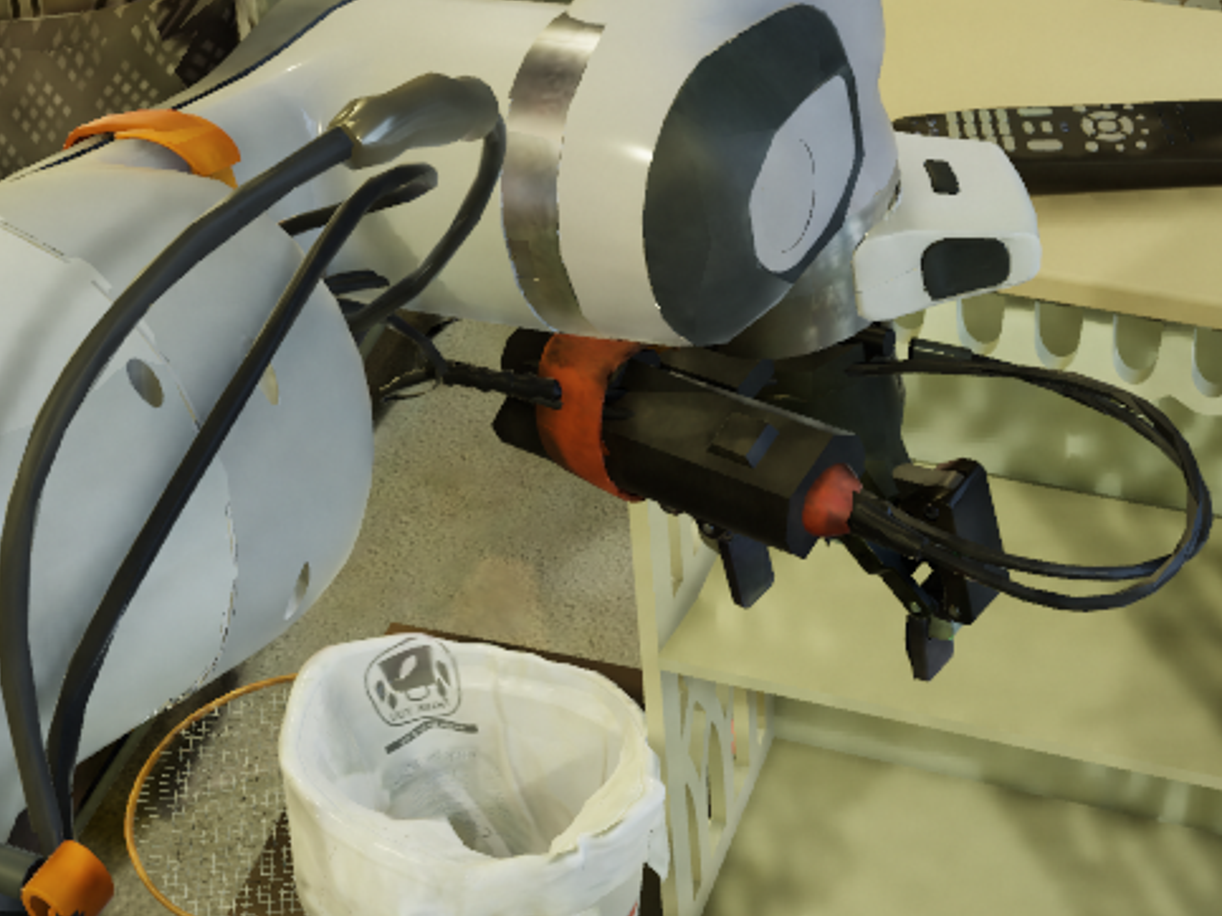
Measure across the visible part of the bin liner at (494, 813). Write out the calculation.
Actual span ~ 26.2 cm
Endpoints: (278, 758), (669, 859)
Span in pixels = sqrt((669 - 278)**2 + (859 - 758)**2) = 404 px
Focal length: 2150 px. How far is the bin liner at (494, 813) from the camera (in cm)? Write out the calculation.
Distance from the camera = focal length * actual span / span in pixels = 2150 * 26.2 / 404 = 139.4 cm
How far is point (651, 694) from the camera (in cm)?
135.0
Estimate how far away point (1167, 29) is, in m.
1.151
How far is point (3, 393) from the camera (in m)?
0.373
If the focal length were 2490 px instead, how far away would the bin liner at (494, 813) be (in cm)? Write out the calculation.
Distance from the camera = focal length * actual span / span in pixels = 2490 * 26.2 / 404 = 161.5 cm
